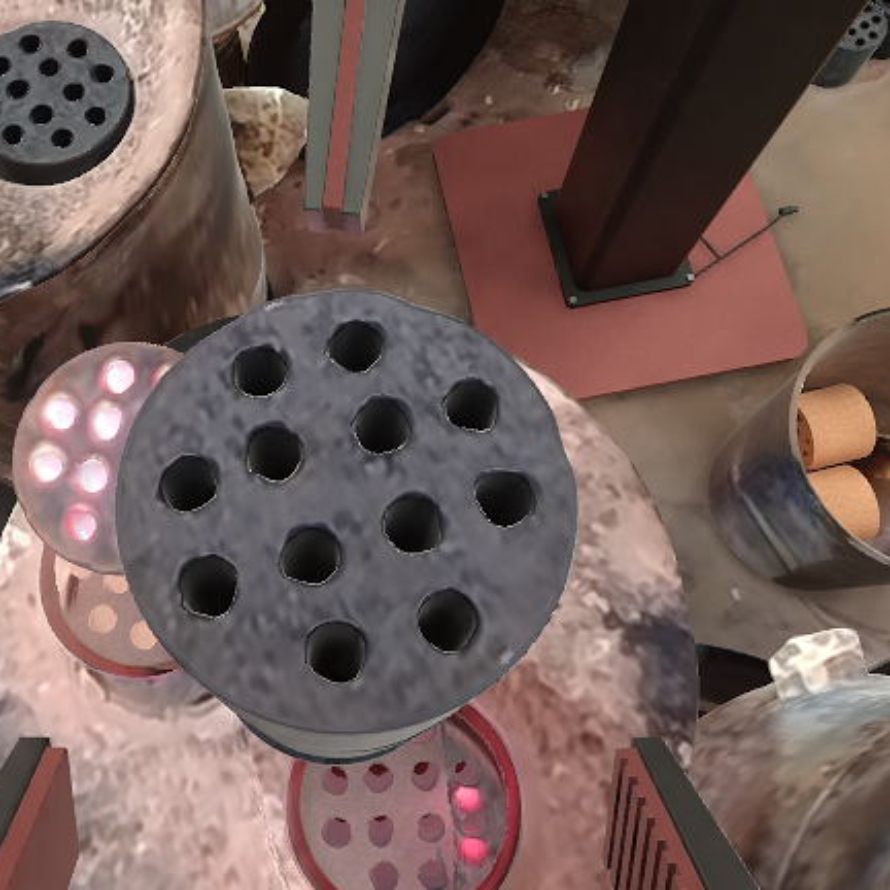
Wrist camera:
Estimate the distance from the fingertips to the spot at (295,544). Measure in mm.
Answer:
The spot at (295,544) is 55 millimeters away.
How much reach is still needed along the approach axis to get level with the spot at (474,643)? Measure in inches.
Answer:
I'd say 1.3 inches.
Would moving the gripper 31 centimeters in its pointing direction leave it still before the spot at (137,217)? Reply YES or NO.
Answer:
YES.
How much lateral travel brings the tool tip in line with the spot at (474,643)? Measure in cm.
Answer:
Probably 2.7 centimeters right.
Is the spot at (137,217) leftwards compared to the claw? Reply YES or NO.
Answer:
YES.
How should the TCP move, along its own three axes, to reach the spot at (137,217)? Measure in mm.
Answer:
Move 113 millimeters left, 48 millimeters up and 410 millimeters forward.
